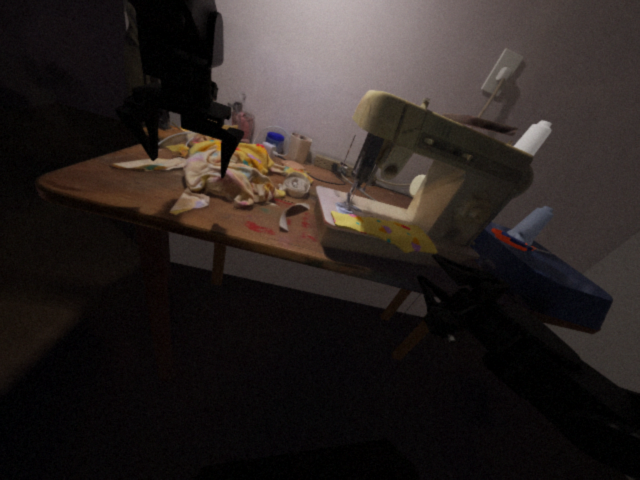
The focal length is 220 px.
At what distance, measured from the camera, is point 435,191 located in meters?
0.49

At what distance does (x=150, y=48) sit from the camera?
243 mm

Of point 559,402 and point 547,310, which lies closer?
point 559,402

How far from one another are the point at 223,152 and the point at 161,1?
154 mm

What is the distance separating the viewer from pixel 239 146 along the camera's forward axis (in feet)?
1.94

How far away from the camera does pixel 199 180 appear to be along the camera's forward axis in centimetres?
44.4

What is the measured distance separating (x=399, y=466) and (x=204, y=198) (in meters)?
0.84

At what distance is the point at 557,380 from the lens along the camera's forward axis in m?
0.23

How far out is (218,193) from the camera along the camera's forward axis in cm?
46.4

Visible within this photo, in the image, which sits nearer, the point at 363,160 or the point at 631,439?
the point at 631,439

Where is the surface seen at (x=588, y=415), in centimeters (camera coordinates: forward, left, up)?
(21.3, -25.9, -16.9)

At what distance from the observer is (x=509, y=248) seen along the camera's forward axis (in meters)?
0.58

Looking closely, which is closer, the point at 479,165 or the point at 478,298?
the point at 478,298

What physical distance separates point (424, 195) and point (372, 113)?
0.25 m

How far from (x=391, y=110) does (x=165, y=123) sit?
0.57 metres

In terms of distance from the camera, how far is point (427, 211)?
0.50 meters

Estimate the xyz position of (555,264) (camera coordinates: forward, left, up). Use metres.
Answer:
(0.602, -0.642, -0.067)
